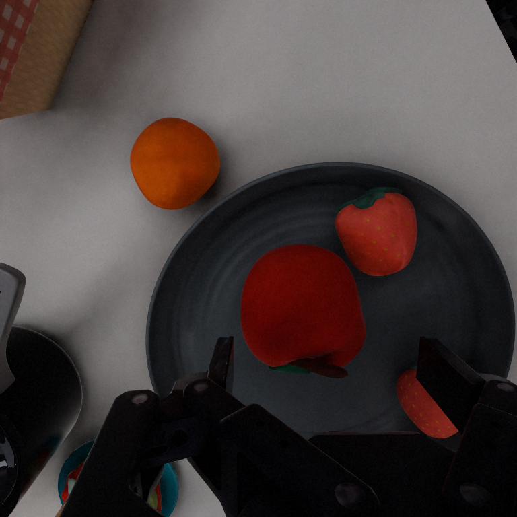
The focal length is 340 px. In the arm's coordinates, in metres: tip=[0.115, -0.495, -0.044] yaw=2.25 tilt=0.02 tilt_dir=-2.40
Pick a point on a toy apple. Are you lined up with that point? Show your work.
Toy apple: at (305, 283)
Where the gripper would land: (319, 338)
Offset right in the image ≈ -0.006 m
Offset up in the image ≈ 0.027 m
Image right, in the arm's axes = (cos(yaw), sin(yaw)) = (cos(2.25), sin(2.25)) = (-0.628, 0.778)
Image up, in the arm's axes = (-sin(yaw), cos(yaw)) = (-0.778, -0.628)
Move = offset right · image right + offset up · image up = -0.006 · (-0.628, 0.778) + 0.027 · (-0.778, -0.628) = (-0.017, -0.022) m
New position = tip + move = (0.115, -0.495) + (-0.017, -0.022) = (0.098, -0.517) m
Distance to move = √((-0.017)² + (-0.022)²) = 0.028 m
Lined up (within 0.02 m)? 0.028 ≥ 0.02, so no
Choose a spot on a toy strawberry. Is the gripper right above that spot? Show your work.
Toy strawberry: at (390, 214)
Where the gripper would land: (319, 338)
Offset right in the image ≈ 0.044 m
Offset up in the image ≈ 0.061 m
Image right, in the arm's axes = (cos(yaw), sin(yaw)) = (cos(2.25), sin(2.25)) = (-0.628, 0.778)
Image up, in the arm's axes = (-sin(yaw), cos(yaw)) = (-0.778, -0.628)
Move = offset right · image right + offset up · image up = 0.044 · (-0.628, 0.778) + 0.061 · (-0.778, -0.628) = (-0.075, -0.004) m
New position = tip + move = (0.115, -0.495) + (-0.075, -0.004) = (0.040, -0.499) m
Distance to move = √((-0.075)² + (-0.004)²) = 0.075 m
Lined up (within 0.02 m)? 0.075 ≥ 0.02, so no
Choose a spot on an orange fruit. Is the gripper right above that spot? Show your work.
Orange fruit: at (180, 148)
Where the gripper would land: (319, 338)
Offset right in the image ≈ -0.076 m
Offset up in the image ≈ 0.099 m
Image right, in the arm's axes = (cos(yaw), sin(yaw)) = (cos(2.25), sin(2.25)) = (-0.628, 0.778)
Image up, in the arm's axes = (-sin(yaw), cos(yaw)) = (-0.778, -0.628)
Move = offset right · image right + offset up · image up = -0.076 · (-0.628, 0.778) + 0.099 · (-0.778, -0.628) = (-0.029, -0.121) m
New position = tip + move = (0.115, -0.495) + (-0.029, -0.121) = (0.086, -0.616) m
Distance to move = √((-0.029)² + (-0.121)²) = 0.124 m
Lined up (within 0.02 m)? 0.124 ≥ 0.02, so no
